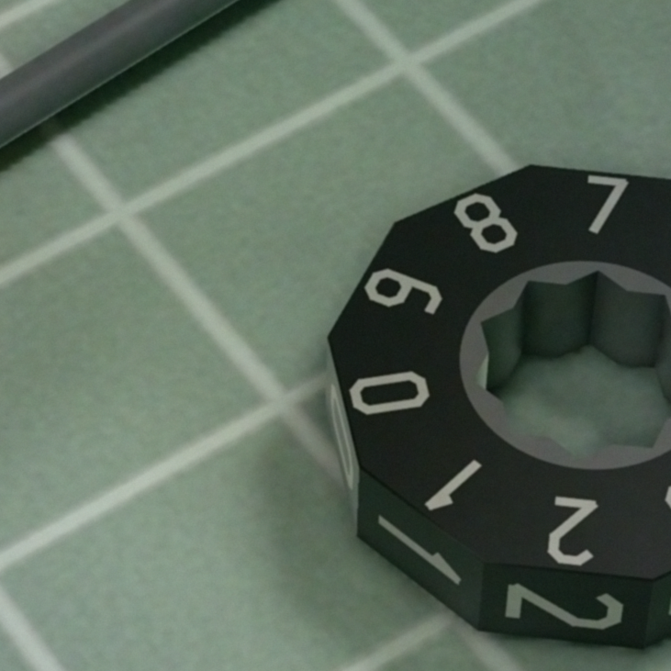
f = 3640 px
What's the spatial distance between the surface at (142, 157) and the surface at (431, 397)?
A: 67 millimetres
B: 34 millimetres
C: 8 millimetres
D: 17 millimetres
A
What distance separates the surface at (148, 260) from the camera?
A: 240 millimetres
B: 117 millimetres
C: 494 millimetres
C
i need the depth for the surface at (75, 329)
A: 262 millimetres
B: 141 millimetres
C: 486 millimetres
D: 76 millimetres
C
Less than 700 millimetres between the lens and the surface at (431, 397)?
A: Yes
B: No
A
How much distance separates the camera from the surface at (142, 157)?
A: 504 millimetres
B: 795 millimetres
A
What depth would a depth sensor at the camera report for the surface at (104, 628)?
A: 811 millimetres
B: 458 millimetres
B
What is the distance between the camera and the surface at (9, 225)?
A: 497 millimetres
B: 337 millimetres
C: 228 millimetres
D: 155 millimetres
A
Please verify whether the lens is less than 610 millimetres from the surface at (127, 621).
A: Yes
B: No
A
